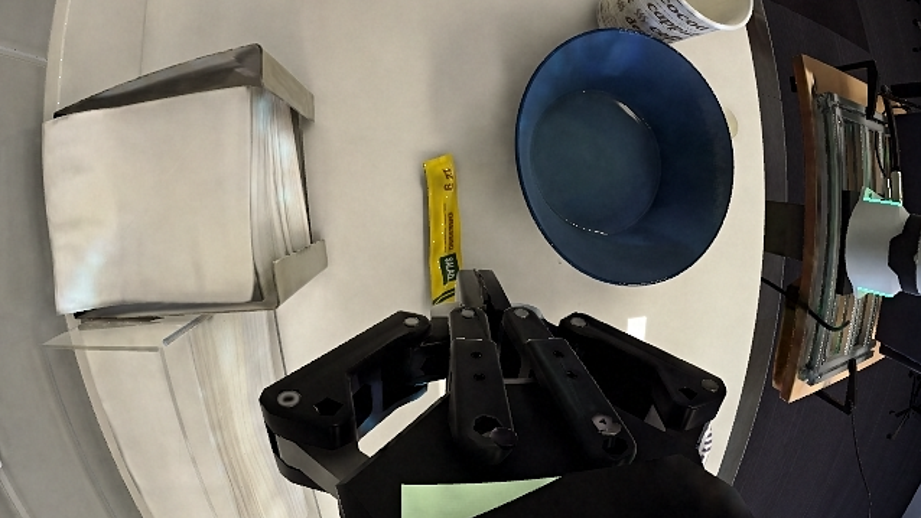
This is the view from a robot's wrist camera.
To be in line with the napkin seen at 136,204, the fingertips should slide 19.1 centimeters left.
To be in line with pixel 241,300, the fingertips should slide 12.3 centimeters left.
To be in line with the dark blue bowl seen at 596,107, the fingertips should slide 12.0 centimeters right.
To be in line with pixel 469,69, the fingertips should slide 1.9 centimeters right.
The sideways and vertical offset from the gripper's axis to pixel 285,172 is 11.0 centimeters left and 3.8 centimeters up.
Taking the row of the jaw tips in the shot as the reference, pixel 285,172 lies above it.
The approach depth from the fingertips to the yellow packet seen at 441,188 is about 13.0 centimeters.
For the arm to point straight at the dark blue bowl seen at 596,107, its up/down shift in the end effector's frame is 8.7 centimeters up.
